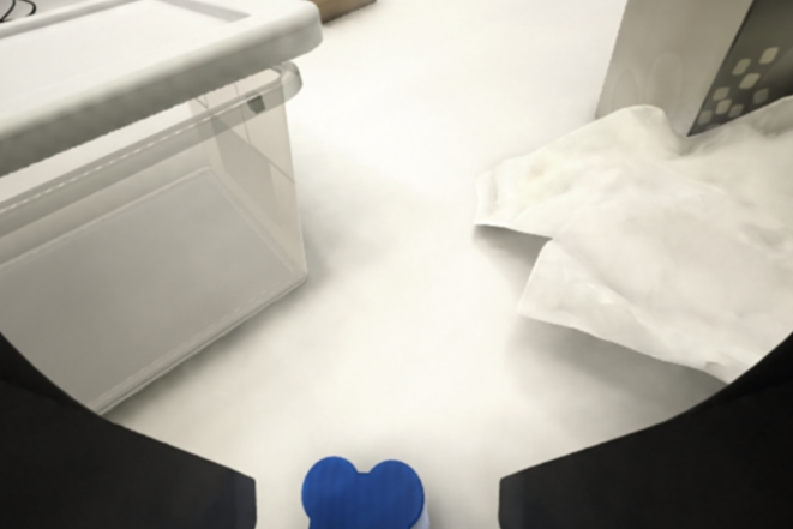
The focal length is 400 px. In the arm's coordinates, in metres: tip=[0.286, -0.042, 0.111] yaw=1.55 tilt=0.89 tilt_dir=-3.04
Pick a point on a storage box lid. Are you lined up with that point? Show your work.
Storage box lid: at (188, 47)
Going straight down, the gripper lands at: (385, 514)
Error right in the image ≈ -0.053 m
Error up in the image ≈ 0.115 m
Image right, in the arm's axes = (cos(yaw), sin(yaw)) = (cos(1.55), sin(1.55)) = (0.021, 1.000)
Image up, in the arm's axes = (-sin(yaw), cos(yaw)) = (-1.000, 0.021)
Move = error right · image right + error up · image up = -0.053 · (0.021, 1.000) + 0.115 · (-1.000, 0.021) = (-0.116, -0.051) m
New position = tip + move = (0.286, -0.042) + (-0.116, -0.051) = (0.170, -0.093) m
Distance to move = √((-0.116)² + (-0.051)²) = 0.127 m
Lined up (within 0.02 m)? 0.127 ≥ 0.02, so no
